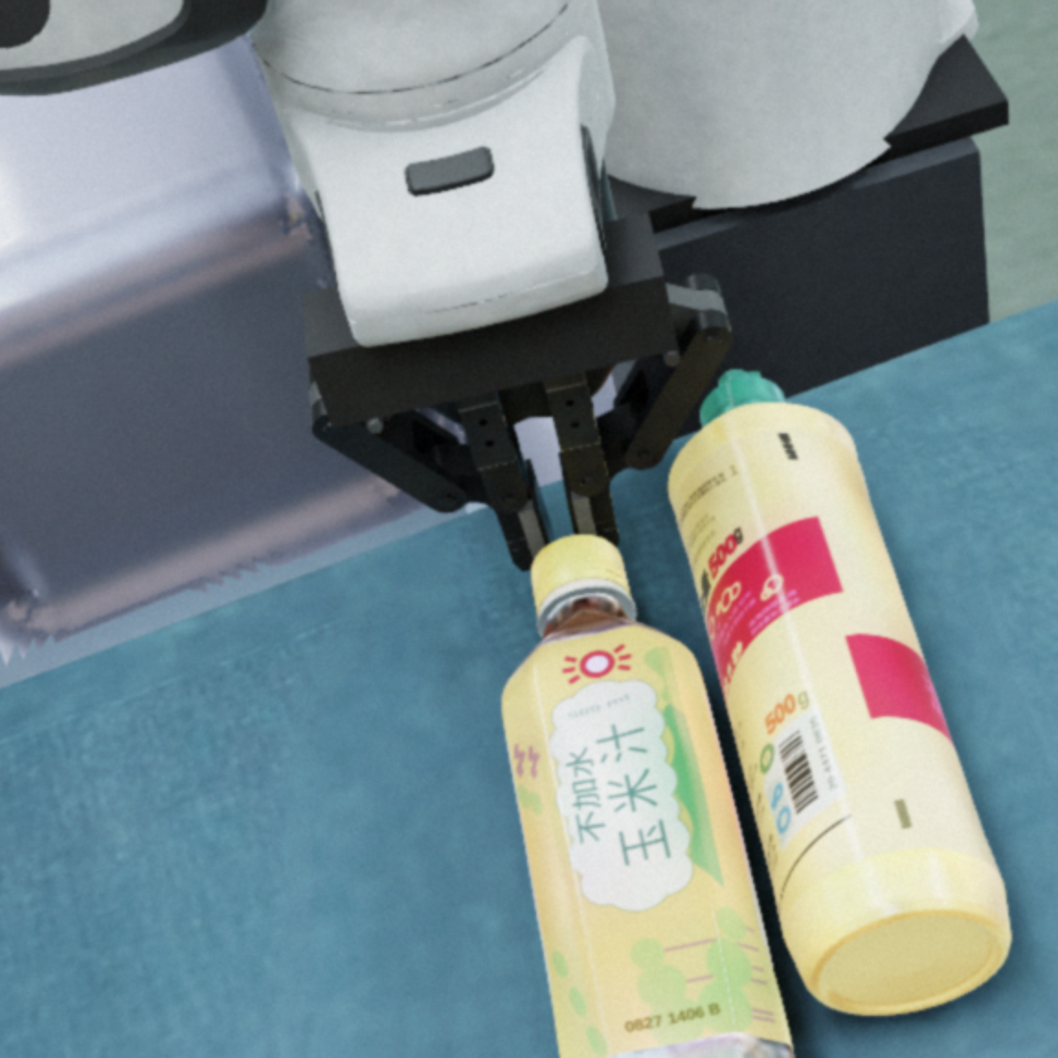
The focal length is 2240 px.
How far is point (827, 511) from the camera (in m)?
0.670
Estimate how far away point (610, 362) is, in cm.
56.5
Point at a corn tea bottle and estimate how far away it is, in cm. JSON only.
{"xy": [603, 763], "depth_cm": 62.2}
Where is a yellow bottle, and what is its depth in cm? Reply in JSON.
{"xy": [866, 783], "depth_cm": 60.0}
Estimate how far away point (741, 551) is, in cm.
66.9
